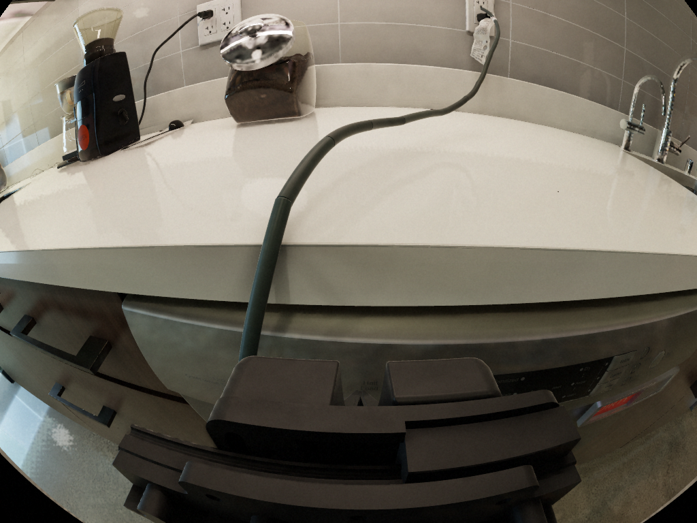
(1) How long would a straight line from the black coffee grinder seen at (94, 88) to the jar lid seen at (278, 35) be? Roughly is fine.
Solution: The distance is about 41 cm.
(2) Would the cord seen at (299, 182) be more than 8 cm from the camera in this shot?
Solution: yes
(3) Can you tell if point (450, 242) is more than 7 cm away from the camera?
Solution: yes
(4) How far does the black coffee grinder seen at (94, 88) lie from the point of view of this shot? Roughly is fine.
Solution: Approximately 37 cm.
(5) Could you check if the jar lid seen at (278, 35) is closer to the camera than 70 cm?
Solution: yes
